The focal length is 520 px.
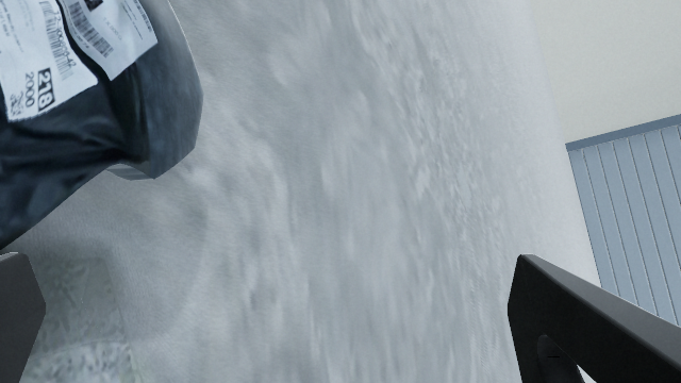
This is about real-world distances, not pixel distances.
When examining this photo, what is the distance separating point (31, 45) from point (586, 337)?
0.532 m

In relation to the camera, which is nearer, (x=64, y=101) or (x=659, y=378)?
(x=659, y=378)

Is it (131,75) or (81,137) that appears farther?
(131,75)

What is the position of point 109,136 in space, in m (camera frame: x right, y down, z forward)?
(-0.239, -0.057, 0.534)

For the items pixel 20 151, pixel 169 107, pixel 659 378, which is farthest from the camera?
pixel 169 107

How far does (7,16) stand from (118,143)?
148mm

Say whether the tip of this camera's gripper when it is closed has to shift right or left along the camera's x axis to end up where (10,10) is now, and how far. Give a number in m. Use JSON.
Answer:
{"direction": "left", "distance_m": 0.277}

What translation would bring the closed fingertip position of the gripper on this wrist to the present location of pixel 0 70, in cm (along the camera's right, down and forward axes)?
(-28.7, -12.3, 35.7)

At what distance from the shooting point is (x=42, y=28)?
473mm

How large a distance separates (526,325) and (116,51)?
54.9cm

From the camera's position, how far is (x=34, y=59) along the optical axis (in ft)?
1.553

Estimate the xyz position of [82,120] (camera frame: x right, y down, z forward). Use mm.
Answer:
(-256, -70, 512)

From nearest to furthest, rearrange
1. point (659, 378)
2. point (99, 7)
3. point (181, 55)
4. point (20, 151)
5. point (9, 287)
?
point (659, 378) < point (9, 287) < point (20, 151) < point (99, 7) < point (181, 55)

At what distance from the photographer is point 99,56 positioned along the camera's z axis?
518 mm

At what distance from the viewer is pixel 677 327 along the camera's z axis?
6.1cm

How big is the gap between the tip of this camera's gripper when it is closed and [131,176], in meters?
0.548

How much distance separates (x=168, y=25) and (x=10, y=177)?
26.7 centimetres

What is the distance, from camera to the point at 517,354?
94mm

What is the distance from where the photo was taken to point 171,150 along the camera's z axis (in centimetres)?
61.9

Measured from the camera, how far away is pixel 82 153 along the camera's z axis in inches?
20.34

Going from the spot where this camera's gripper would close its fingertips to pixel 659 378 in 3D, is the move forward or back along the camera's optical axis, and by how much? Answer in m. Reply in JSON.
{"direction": "back", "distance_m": 0.043}

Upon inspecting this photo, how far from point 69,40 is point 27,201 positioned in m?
0.159

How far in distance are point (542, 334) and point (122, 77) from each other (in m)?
0.545

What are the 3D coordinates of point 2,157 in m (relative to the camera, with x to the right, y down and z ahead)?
(-0.309, -0.031, 0.472)

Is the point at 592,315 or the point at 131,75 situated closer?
the point at 592,315

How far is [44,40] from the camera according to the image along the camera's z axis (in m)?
0.477

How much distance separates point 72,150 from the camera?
0.509 m
